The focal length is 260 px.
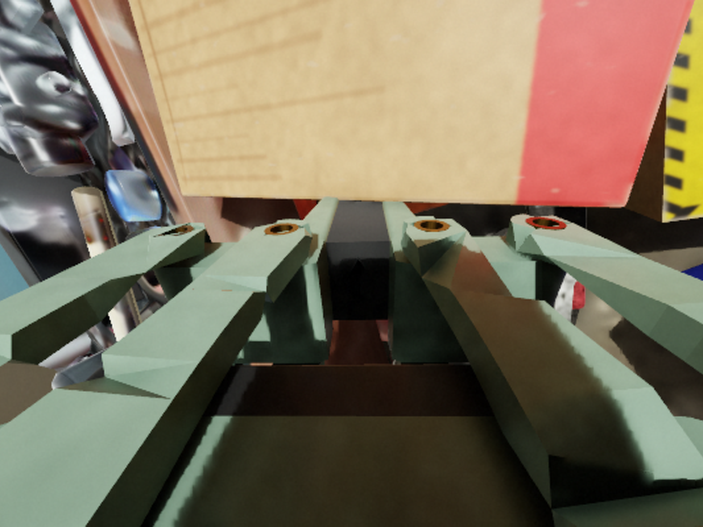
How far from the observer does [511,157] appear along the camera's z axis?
0.06 meters

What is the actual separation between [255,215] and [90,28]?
0.329 feet

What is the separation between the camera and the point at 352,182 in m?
0.08

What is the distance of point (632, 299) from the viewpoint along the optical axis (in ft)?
0.09

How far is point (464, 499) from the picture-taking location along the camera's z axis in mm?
16

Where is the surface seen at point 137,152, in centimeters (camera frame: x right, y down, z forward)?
(-16.4, -8.6, 20.7)

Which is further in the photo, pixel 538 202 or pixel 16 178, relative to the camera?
pixel 16 178

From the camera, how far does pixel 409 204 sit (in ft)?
0.49

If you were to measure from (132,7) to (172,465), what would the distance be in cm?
14.4

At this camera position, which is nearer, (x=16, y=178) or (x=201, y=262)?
(x=201, y=262)

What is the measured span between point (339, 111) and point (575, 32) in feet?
0.18

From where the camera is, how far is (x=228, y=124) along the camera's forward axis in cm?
9.4

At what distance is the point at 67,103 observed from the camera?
18.9 cm

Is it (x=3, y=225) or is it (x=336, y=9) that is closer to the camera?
(x=336, y=9)

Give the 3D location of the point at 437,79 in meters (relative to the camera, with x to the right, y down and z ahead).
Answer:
(0.021, -0.044, 0.062)

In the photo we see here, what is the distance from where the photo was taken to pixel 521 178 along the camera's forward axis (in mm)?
61

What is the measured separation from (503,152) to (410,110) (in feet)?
0.08
